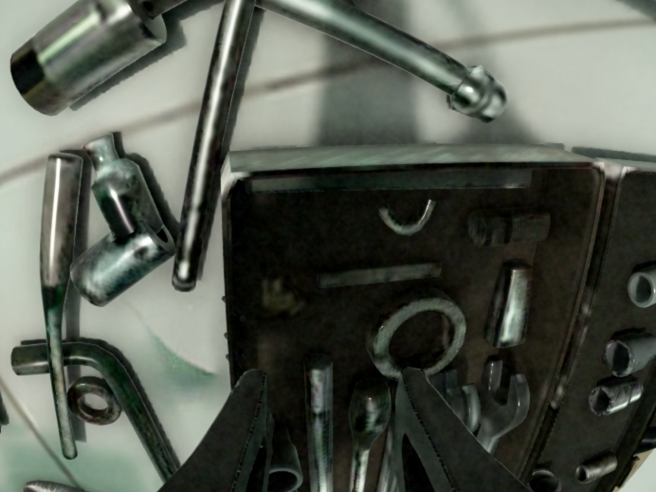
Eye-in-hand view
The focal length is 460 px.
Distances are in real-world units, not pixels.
**If I drew a straight line from the spot at (320, 24) to the spot at (363, 291), how long would it be? Round it.**
5 in

**What's the camera's distance to the spot at (334, 417)? Round it.**
10 in

**At what distance from the camera does the spot at (452, 24) appear? Round it.**
7 in

**Distance from camera: which is greater, the spot at (320, 24) or the spot at (417, 87)?**
the spot at (417, 87)

**please estimate depth for the spot at (165, 102)
Round it.**
7 in

**Calculate the distance from the spot at (351, 140) to the spot at (334, 417). Round it.**
6 in

